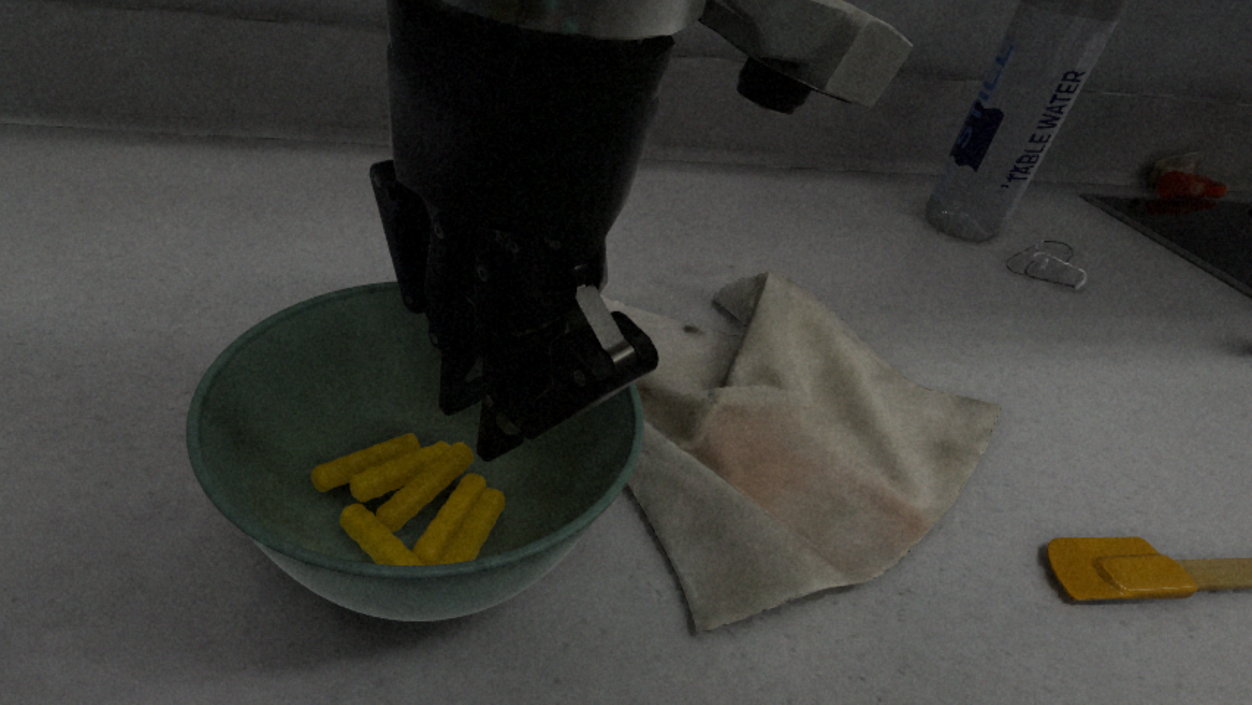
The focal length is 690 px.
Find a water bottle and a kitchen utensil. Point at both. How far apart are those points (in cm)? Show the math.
Water bottle: pixel (1047, 21), depth ≈ 54.4 cm
Kitchen utensil: pixel (1072, 569), depth ≈ 34.3 cm
Offset in the image plane ≈ 40.5 cm
Depth offset = 54.4 - 34.3 = 20.1 cm
Total distance = √(offset in the image plane² + depth offset²) = √(40.5² + 20.1²) = 45.2 cm
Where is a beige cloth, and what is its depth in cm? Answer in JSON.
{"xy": [790, 417], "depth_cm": 39.3}
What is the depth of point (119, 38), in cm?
59.4
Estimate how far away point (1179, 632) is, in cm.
32.8
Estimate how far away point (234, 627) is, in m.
0.28
